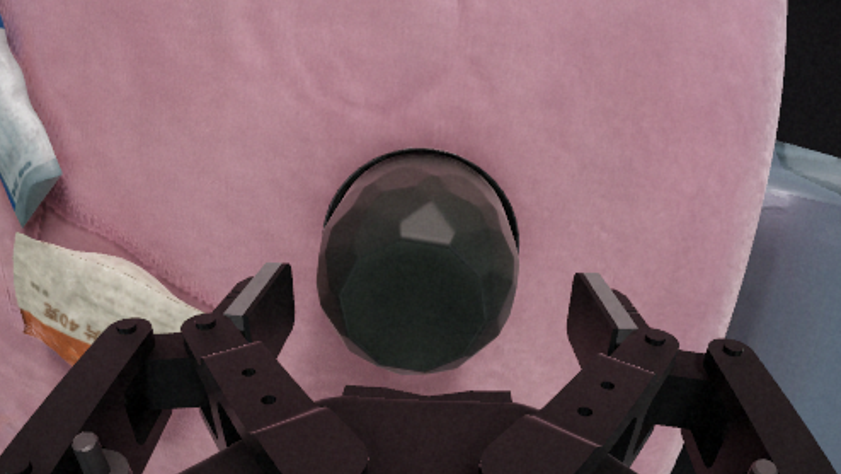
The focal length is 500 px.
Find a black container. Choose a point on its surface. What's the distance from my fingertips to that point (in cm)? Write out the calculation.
Where the fingertips would meet: pixel (431, 289), depth ≈ 15.4 cm
Black container: pixel (382, 261), depth ≈ 14.8 cm
Forward = object depth - fingertip depth = 14.8 - 15.4 = -0.6 cm
Right of the fingertips ≈ -1.5 cm
Down from the fingertips ≈ -0.9 cm
Straight-line distance = √(forward² + right² + down²) = √((-0.6)² + (-1.5)² + (-0.9)²) = 1.8 cm
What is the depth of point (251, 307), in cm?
11.6
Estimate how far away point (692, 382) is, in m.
0.09
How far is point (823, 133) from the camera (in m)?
0.31
